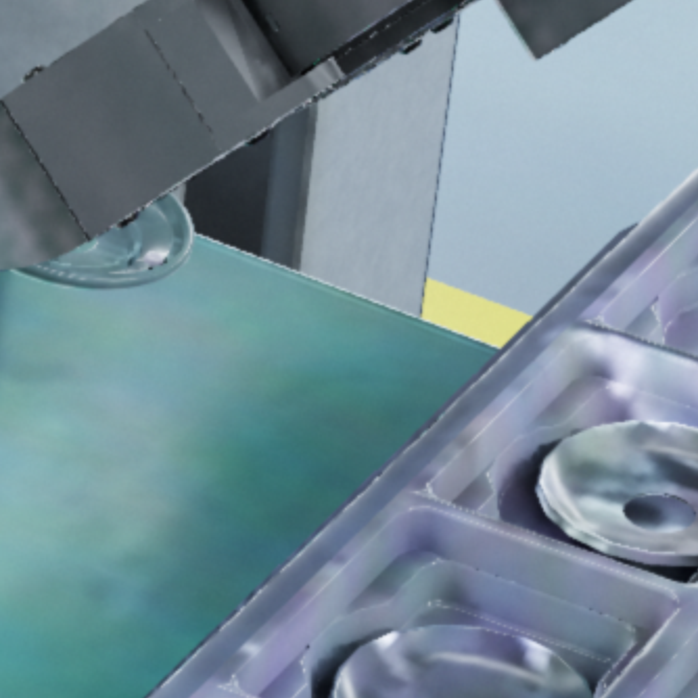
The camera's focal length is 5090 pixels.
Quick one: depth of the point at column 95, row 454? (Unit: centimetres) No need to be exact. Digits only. 99
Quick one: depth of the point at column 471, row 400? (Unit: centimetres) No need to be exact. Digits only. 91
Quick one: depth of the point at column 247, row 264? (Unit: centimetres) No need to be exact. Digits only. 105
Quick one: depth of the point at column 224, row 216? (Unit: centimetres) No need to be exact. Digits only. 112
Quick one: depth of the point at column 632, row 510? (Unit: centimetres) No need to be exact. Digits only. 91
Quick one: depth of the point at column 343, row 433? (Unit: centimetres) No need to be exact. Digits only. 100
